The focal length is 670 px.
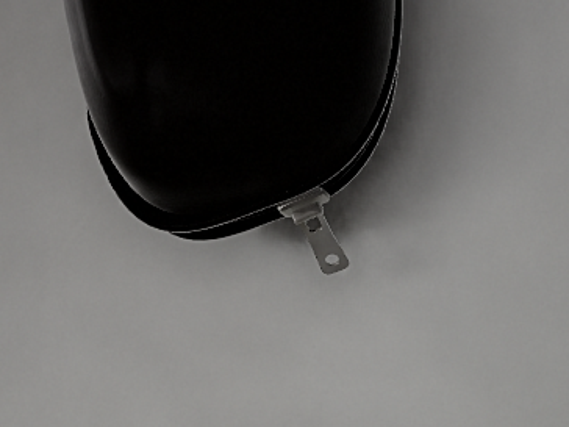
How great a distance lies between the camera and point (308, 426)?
0.153 meters

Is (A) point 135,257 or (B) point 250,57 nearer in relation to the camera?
(B) point 250,57

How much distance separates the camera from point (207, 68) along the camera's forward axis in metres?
0.113

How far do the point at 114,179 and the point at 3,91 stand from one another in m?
0.079

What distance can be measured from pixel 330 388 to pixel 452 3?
3.67 inches

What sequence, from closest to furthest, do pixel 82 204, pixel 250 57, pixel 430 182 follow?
pixel 250 57
pixel 430 182
pixel 82 204

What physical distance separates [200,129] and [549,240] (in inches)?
3.13

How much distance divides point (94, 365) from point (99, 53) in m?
0.088

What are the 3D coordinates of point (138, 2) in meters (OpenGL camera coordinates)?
(-0.025, 0.037, -0.116)

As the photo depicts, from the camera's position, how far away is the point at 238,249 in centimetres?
16.5

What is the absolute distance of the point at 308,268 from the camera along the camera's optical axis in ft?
0.524

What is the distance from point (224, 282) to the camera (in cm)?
16.5

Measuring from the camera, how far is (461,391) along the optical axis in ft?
0.479

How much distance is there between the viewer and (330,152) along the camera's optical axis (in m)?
0.123

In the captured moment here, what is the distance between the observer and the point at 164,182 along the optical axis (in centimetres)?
12.0

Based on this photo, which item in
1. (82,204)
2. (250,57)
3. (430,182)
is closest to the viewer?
(250,57)

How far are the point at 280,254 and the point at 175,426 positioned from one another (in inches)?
1.95

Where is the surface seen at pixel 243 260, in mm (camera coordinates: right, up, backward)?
(-10, -12, -164)

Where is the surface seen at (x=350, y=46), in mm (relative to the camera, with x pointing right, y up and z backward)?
(11, 29, -118)

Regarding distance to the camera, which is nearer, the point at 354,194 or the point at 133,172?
the point at 133,172

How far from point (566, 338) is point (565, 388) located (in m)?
0.010

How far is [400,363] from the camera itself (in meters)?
0.150

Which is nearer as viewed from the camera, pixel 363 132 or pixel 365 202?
pixel 363 132
